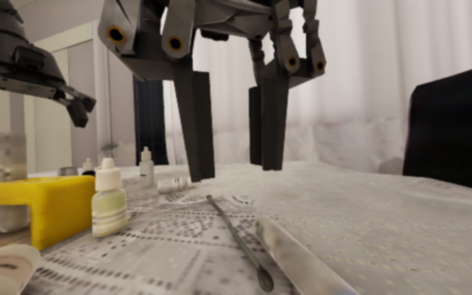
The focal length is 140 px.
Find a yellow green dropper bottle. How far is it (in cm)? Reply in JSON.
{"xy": [113, 217], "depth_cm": 12.1}
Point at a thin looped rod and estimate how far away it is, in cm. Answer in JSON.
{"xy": [266, 289], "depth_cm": 6.4}
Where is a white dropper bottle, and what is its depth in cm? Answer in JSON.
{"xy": [163, 187], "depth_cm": 23.2}
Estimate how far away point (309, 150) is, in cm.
74.4
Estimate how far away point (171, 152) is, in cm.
93.7
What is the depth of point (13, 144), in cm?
13.6
